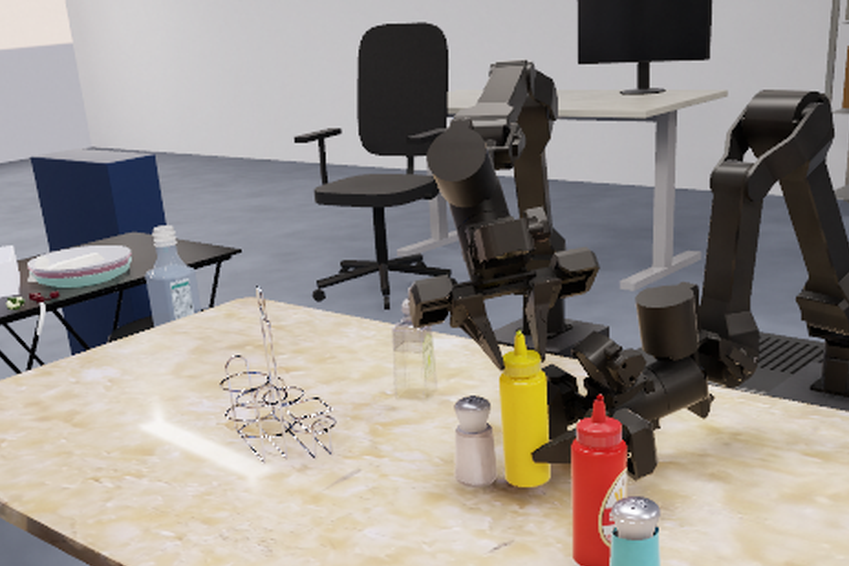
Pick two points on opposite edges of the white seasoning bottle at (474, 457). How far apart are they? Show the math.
True size ~ 6.0 cm
Edges: (473, 432), (476, 487)
Apparent size = sqrt((476 - 473)**2 + (487 - 432)**2) = 55 px
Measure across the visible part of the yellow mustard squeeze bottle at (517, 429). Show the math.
True size ~ 4.7 cm
Edges: (501, 430), (548, 428)
Apparent size = sqrt((548 - 501)**2 + (430 - 428)**2) = 47 px
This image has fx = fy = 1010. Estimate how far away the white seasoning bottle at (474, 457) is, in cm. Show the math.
Depth = focal length * true size / apparent size = 1010 * 6.0 / 55 = 110.2 cm
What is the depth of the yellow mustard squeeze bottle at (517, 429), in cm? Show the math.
Depth = focal length * true size / apparent size = 1010 * 4.7 / 47 = 101.0 cm
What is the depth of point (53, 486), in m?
1.14
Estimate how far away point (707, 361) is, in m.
1.07
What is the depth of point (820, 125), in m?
1.01
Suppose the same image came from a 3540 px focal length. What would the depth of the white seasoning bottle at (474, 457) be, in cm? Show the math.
Depth = focal length * true size / apparent size = 3540 * 6.0 / 55 = 386.2 cm
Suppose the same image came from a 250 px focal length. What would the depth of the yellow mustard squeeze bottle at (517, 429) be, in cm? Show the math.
Depth = focal length * true size / apparent size = 250 * 4.7 / 47 = 25.0 cm
